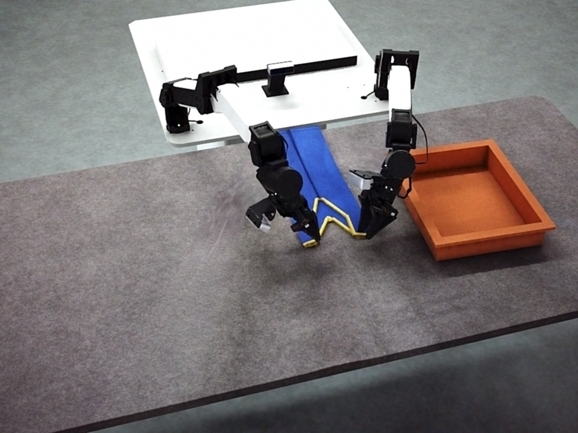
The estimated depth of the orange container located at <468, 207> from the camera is seven feet.
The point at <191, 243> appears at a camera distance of six feet.
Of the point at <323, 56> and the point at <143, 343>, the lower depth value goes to the point at <143, 343>.
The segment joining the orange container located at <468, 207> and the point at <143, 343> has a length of three feet.
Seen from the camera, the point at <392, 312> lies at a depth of six feet.
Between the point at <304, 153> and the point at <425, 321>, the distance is two feet.
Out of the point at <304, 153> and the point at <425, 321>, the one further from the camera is the point at <304, 153>.
